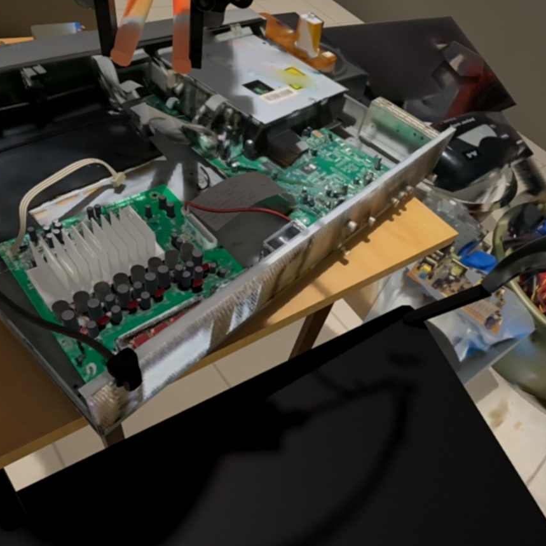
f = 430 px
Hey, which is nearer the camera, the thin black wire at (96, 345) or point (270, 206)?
The thin black wire at (96, 345)

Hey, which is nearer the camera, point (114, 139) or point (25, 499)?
Point (25, 499)

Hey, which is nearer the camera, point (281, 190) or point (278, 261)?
Point (278, 261)

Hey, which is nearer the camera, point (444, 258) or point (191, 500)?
Point (191, 500)

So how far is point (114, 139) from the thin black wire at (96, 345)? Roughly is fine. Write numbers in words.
Twenty-six centimetres

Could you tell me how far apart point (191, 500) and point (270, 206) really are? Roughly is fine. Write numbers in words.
Twenty-six centimetres

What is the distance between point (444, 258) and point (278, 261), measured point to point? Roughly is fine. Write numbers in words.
Fifty-nine centimetres

